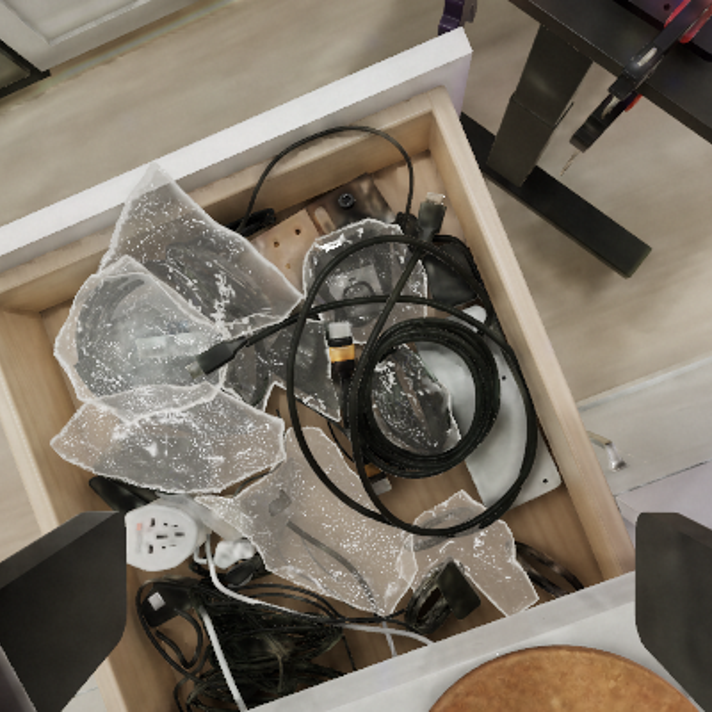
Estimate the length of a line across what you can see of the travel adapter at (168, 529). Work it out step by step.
Actual span ≈ 5.5 cm
Edge pixels: (167, 500), (170, 567)
Span in pixels = √((170 − 167)² + (567 − 500)²) = 67 px
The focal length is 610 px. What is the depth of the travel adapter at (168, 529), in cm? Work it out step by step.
Distance = focal length × actual span ÷ span in pixels = 610 × 5.5 ÷ 67 = 50.1 cm
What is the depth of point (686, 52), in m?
0.524
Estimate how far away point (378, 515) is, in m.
0.506
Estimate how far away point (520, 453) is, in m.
0.515
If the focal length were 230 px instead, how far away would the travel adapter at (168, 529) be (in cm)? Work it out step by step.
Distance = focal length × actual span ÷ span in pixels = 230 × 5.5 ÷ 67 = 18.9 cm
